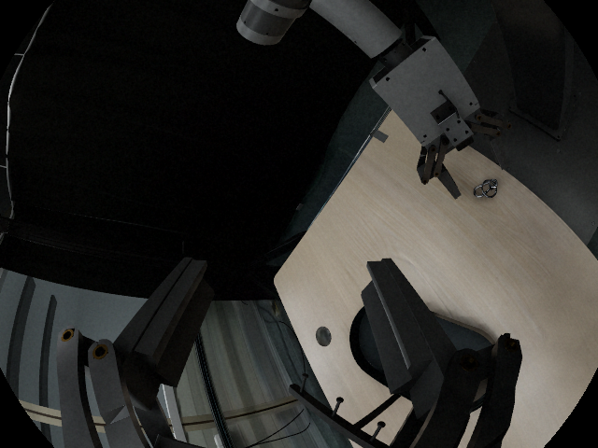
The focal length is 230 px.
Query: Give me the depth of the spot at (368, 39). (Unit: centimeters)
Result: Estimated at 15.8 cm.
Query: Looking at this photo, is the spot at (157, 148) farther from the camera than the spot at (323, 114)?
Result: no
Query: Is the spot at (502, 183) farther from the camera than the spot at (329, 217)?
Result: no
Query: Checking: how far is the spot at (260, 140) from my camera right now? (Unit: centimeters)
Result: It's roughly 125.6 cm from the lens.
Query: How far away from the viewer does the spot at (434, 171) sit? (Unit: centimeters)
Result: The camera is 25.2 cm from the spot at (434, 171).
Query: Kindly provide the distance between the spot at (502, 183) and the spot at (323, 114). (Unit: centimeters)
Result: Close to 134.6 cm.
